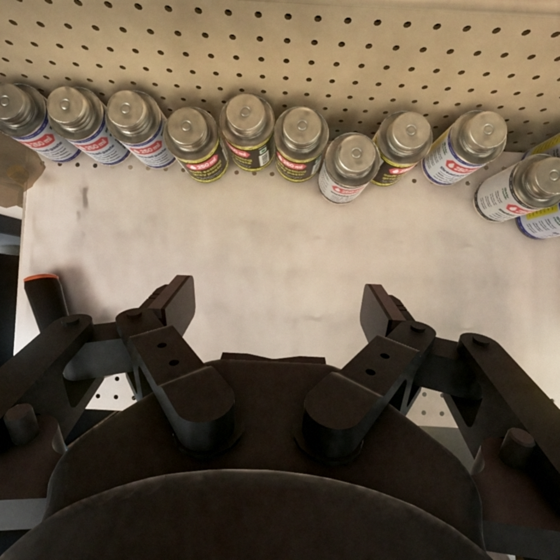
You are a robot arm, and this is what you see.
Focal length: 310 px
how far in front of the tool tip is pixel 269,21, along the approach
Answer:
19.6 cm
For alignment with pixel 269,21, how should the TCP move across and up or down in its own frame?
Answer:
left 1.3 cm, then up 17.0 cm
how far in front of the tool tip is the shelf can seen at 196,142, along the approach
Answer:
24.3 cm
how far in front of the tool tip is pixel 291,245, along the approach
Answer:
28.9 cm
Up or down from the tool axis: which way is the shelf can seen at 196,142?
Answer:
up
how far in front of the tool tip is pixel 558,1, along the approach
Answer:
16.6 cm
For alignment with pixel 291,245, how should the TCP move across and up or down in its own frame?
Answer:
right 1.1 cm, then down 6.0 cm
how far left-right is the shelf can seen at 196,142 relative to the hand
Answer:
left 10.0 cm
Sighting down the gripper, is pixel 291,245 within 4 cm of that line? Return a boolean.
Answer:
false
